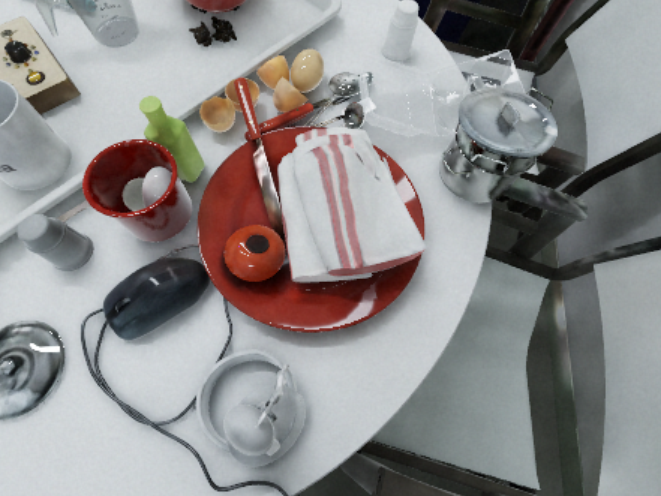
Set the gripper width for the grey shaker located at (53, 234): how wide is it? (Unit: cm) Round it.

4

Which is larger in absolute terms, the striped towel located at (337, 176) or the grey shaker located at (53, 234)?

striped towel

Would the striped towel located at (337, 176) go between two walls 20 cm apart? (yes/no)

Yes.

Tell which is farther away: the steel lid located at (2, 393) or the skimmer located at (333, 86).

skimmer

What's the camera's distance to the striped towel located at (337, 176)? (Unit: cm) Round it.

38

At what distance from the camera does the grey shaker located at (53, 234) appear? (Unit: cm) Round it.

37

